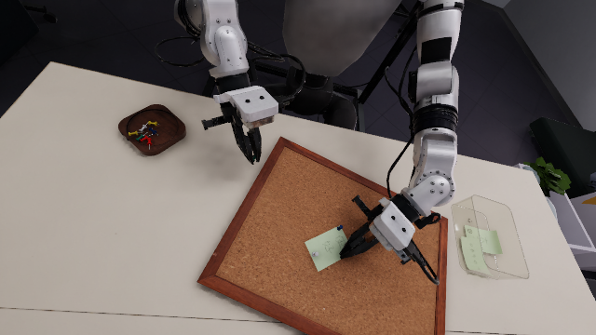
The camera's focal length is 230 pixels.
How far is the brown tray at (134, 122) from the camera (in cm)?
40.2
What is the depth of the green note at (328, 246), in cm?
39.1
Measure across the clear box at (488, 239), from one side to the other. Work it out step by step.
Physical span ≈ 12.6 cm
Edge pixels: (457, 249), (517, 231)
Apparent span = √((517 − 457)² + (249 − 231)²) = 63 px
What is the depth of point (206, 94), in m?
1.314
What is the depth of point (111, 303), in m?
0.310
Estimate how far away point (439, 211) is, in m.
0.521
